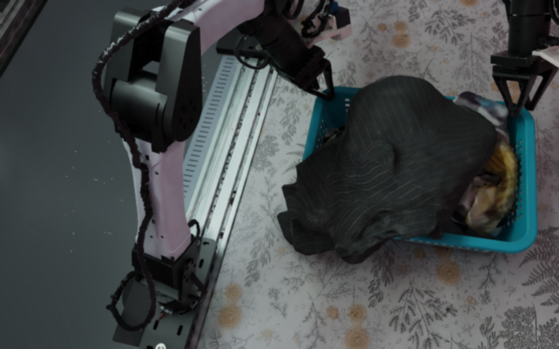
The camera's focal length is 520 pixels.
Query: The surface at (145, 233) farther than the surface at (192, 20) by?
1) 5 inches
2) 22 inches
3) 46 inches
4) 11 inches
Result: 1) 5 inches
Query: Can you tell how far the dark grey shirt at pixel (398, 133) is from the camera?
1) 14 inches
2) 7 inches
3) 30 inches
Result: 3) 30 inches
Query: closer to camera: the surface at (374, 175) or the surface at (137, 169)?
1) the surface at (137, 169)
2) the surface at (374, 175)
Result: 1) the surface at (137, 169)
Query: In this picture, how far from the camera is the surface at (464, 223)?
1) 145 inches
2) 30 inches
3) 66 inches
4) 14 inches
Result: 2) 30 inches
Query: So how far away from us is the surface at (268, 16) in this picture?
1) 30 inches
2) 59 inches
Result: 1) 30 inches
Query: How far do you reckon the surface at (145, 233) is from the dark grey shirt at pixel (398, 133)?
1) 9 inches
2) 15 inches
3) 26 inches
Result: 2) 15 inches
